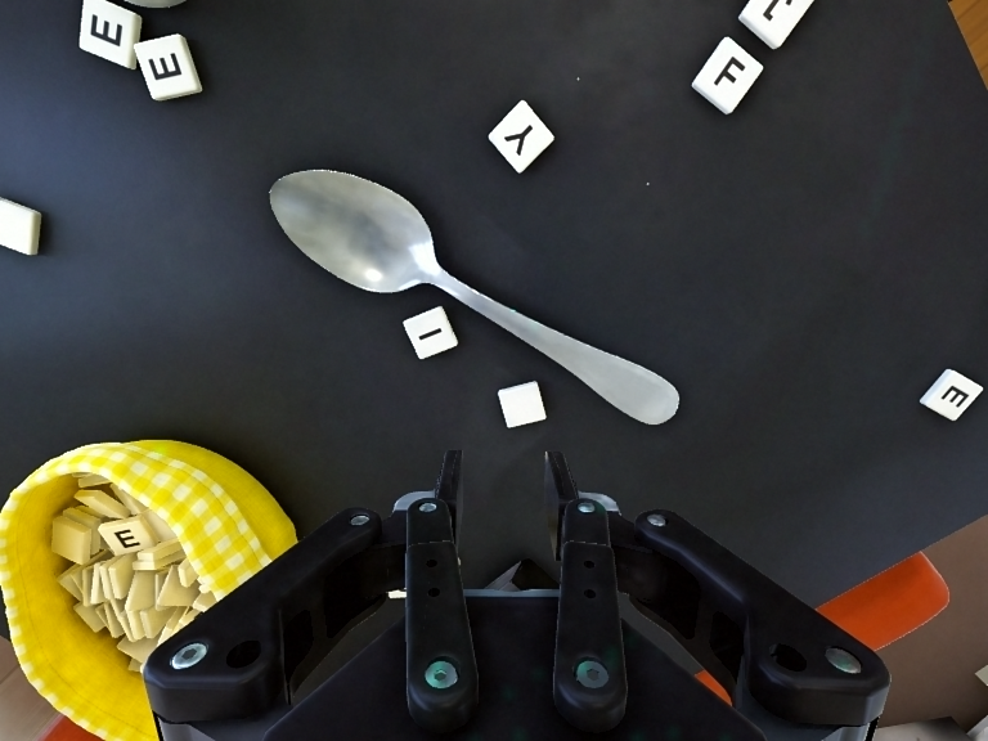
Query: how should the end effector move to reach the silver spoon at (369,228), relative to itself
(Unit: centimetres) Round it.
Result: Estimate: 6cm left, 9cm up and 5cm forward.
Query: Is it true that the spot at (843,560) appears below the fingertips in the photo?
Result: Yes.
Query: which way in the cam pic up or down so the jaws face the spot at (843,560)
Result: Nudge it down.
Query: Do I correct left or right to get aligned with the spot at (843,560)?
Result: Right, no doubt.
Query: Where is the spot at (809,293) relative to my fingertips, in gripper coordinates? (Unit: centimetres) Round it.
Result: Move 14cm right, 6cm up and 5cm forward.
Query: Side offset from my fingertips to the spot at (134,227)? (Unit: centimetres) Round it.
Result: 16cm left, roughly.
